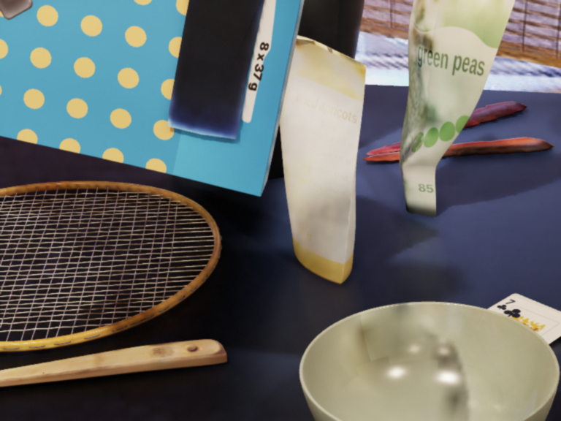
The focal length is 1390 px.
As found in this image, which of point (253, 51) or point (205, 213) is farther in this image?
point (205, 213)

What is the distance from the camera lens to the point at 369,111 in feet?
4.746

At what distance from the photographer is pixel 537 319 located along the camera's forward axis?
1.043 meters

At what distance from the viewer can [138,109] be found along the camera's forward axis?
89.0 centimetres

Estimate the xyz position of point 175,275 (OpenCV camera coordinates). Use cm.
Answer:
(-8.6, 5.4, 114.7)

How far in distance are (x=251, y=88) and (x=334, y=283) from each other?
0.287 meters

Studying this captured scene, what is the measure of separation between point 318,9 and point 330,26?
27mm

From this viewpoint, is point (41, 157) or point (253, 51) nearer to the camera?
point (253, 51)

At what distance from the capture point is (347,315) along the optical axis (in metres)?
1.074

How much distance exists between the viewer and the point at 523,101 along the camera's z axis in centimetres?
144.9

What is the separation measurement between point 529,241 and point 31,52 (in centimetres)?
47.8

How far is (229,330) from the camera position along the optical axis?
3.490ft

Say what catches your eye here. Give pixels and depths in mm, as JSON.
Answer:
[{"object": "reddish-pink strip", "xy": [494, 110], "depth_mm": 1408}, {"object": "badminton racket", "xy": [193, 284], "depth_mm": 1113}, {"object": "cream food pouch", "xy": [321, 82], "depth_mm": 1085}, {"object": "wooden spoon", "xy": [207, 351], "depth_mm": 1020}, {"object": "orange-red strip", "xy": [484, 150], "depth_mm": 1327}]

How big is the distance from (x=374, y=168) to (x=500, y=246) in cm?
19.5

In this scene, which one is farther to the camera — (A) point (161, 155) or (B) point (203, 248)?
(B) point (203, 248)

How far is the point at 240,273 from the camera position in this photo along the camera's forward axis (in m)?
1.144

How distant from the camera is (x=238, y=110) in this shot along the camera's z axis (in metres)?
0.877

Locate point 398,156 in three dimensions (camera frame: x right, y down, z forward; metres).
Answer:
(0.112, -0.052, 1.327)
